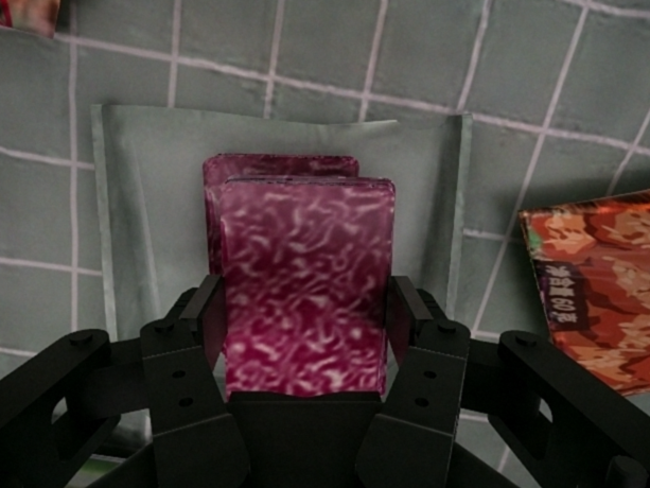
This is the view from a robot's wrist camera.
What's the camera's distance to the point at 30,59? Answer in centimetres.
15.8 cm
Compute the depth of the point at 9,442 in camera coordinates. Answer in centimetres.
7.3 cm
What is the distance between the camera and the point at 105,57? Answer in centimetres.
15.9 cm
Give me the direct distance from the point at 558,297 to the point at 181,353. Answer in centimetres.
15.0 cm
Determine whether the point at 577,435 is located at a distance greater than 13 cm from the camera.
nope
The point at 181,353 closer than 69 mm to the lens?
nope
